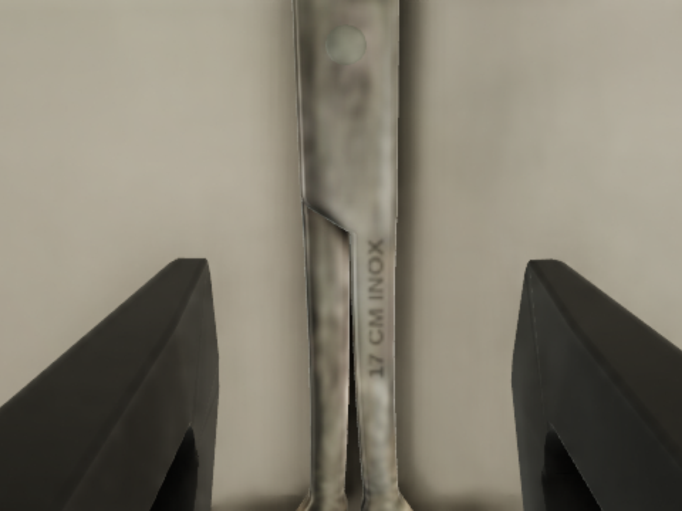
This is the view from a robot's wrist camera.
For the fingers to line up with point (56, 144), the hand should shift 1.4 inches left.
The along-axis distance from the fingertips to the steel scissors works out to 1.2 inches.
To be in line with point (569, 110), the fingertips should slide 1.0 inches right.
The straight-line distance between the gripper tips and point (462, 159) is 1.4 inches.
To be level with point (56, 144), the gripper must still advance 1.4 inches.
